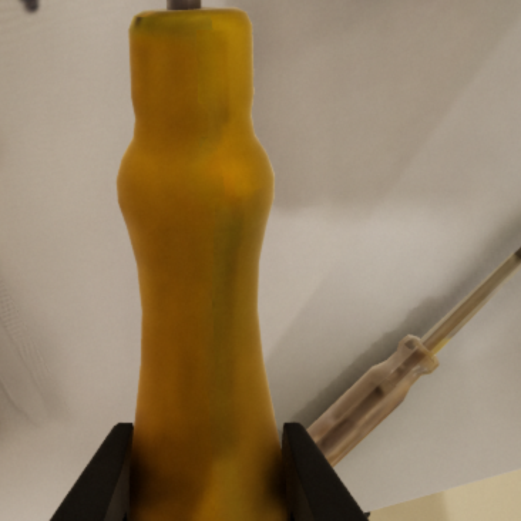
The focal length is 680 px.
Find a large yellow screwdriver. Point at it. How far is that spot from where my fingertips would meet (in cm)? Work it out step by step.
Where the fingertips would meet: pixel (208, 446), depth ≈ 12.5 cm
Large yellow screwdriver: pixel (214, 447), depth ≈ 10.3 cm
Ahead = object depth - fingertip depth = 10.3 - 12.5 = -2.2 cm
Right of the fingertips ≈ 0.1 cm
Down from the fingertips ≈ -0.7 cm
Total distance = sqrt(ahead^2 + right^2 + down^2) = sqrt((-2.2)^2 + 0.1^2 + (-0.7)^2) = 2.3 cm
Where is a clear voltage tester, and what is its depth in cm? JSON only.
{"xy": [370, 399], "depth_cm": 17.4}
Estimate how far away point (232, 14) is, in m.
0.09
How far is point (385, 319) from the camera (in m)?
0.18
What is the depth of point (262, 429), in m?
0.11
